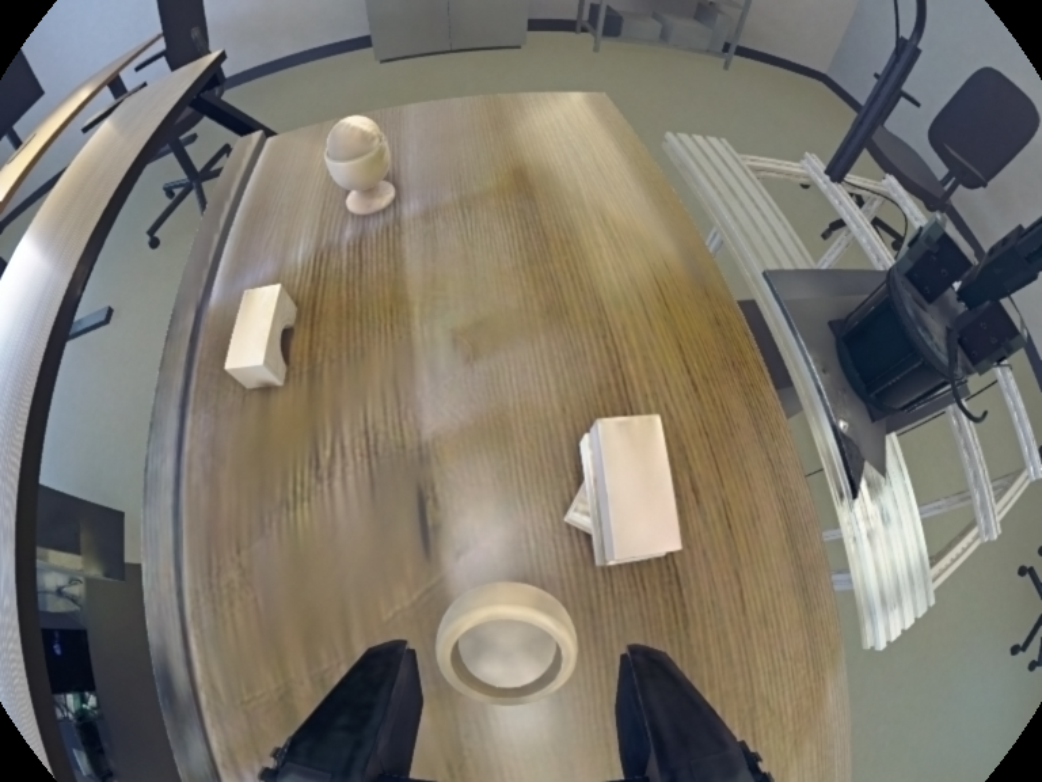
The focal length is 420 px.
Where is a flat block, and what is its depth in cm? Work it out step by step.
Location: (646, 475)
Endpoints: (598, 490), (671, 481)
Size in pixels = sqrt((671 - 598)^2 + (490 - 481)^2) = 74 px
Actual size: about 3.1 cm
Distance = focal length * actual size / size in pixels = 420 * 3.1 / 74 = 17.6 cm
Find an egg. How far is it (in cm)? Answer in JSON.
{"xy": [342, 145], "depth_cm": 23.8}
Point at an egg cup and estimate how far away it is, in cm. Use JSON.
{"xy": [371, 196], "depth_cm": 29.3}
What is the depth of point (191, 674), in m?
0.156
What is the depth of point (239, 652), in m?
0.169
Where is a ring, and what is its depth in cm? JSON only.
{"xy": [448, 636], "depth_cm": 10.2}
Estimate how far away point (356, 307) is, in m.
0.263
